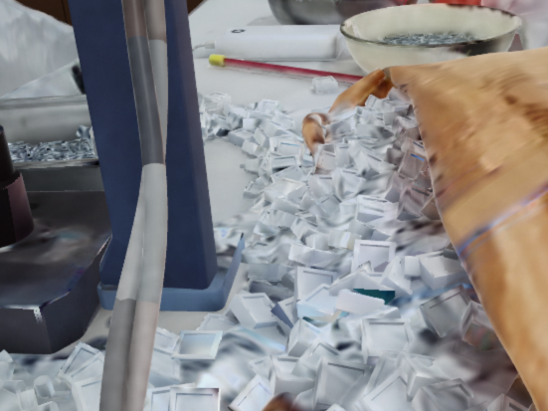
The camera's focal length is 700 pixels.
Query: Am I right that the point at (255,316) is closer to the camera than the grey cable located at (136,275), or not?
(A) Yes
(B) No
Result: B
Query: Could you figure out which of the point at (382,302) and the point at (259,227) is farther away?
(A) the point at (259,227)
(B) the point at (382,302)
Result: A
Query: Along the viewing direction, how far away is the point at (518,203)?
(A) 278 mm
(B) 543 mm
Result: A
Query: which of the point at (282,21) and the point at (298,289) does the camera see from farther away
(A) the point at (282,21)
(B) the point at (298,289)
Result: A
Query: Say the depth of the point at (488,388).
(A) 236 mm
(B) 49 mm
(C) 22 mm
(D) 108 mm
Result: A
